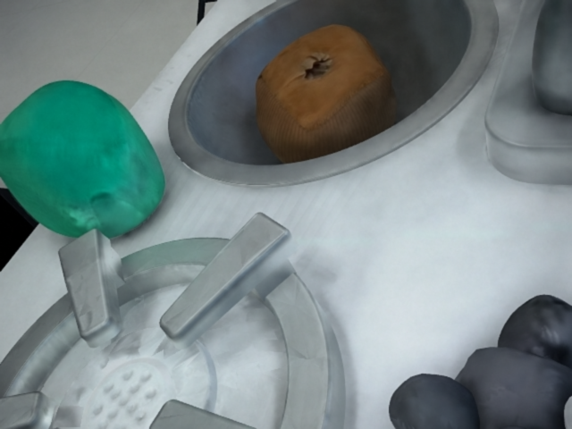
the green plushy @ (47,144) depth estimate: 23.0 cm.
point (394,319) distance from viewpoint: 17.9 cm.
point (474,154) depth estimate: 21.2 cm.
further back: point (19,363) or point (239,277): Point (19,363).
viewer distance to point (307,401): 15.9 cm.
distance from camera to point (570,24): 16.8 cm.
